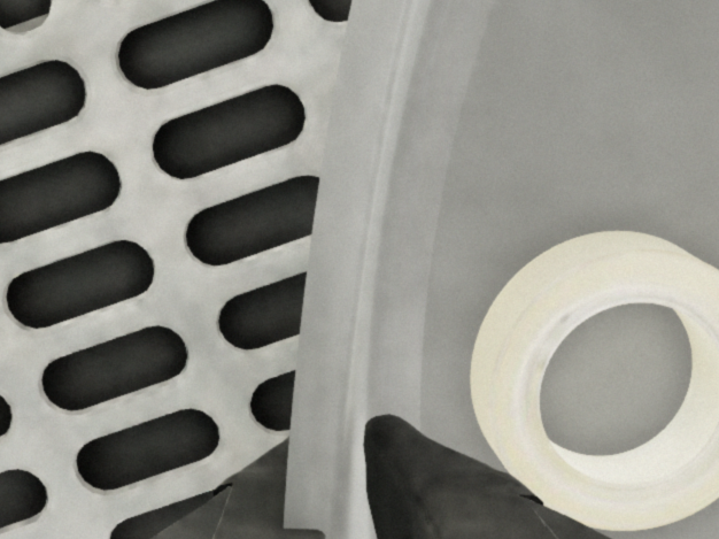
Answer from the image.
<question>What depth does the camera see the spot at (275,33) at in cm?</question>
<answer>19.2 cm</answer>
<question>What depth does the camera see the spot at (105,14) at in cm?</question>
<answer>18.9 cm</answer>
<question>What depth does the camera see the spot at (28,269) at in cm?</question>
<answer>19.6 cm</answer>
